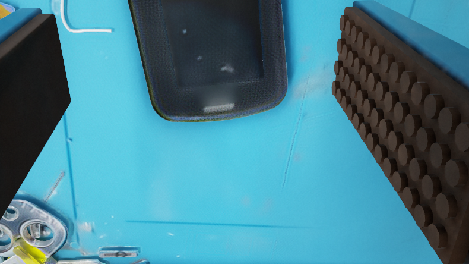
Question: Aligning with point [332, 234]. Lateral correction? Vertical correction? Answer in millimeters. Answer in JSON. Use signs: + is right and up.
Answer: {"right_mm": 56, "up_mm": -97}

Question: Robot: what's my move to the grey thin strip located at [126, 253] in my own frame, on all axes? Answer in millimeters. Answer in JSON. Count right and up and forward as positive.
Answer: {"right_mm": -32, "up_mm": -104, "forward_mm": 43}

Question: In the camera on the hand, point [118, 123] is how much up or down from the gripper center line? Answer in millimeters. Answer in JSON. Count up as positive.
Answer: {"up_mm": -43}

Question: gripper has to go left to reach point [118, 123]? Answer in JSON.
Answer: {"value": true}

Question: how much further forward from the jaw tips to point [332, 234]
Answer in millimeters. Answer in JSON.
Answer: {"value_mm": 46}

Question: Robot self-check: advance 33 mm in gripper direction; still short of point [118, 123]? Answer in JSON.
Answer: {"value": true}

